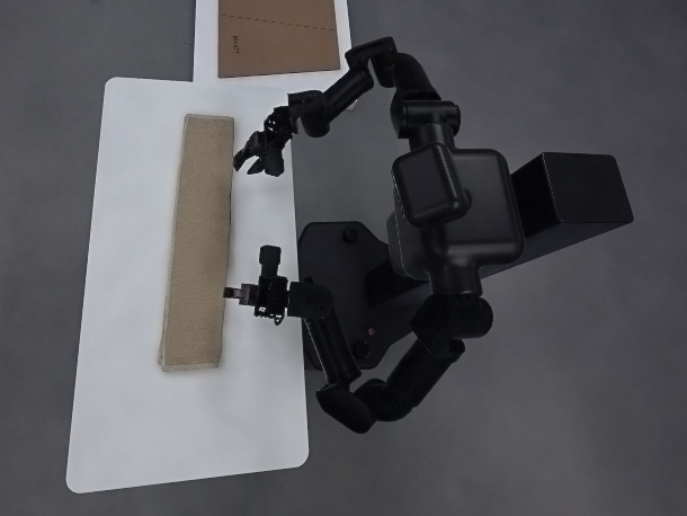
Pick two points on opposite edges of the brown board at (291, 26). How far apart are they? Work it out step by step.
Physical size ≈ 66.8 cm
Opposite edges: (218, 28), (336, 26)
Size in pixels = √((336 − 218)² + (28 − 26)²) = 118 px
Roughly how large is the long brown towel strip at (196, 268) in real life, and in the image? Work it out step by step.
Physical size ≈ 79.3 cm
Opposite edges: (188, 370), (210, 115)
Size in pixels = √((210 − 188)² + (370 − 115)²) = 256 px
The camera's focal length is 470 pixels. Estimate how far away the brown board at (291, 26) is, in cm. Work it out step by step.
Depth = focal length × physical size / size in pixels = 470 × 66.8 / 118 = 266.1 cm
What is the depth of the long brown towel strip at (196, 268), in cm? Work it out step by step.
Depth = focal length × physical size / size in pixels = 470 × 79.3 / 256 = 145.6 cm
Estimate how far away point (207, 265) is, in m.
1.378
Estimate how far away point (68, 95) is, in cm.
232.9
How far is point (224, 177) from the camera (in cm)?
148.9
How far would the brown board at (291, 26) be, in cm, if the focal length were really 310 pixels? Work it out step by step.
Depth = focal length × physical size / size in pixels = 310 × 66.8 / 118 = 175.5 cm
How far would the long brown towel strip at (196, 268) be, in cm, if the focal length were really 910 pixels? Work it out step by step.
Depth = focal length × physical size / size in pixels = 910 × 79.3 / 256 = 281.9 cm
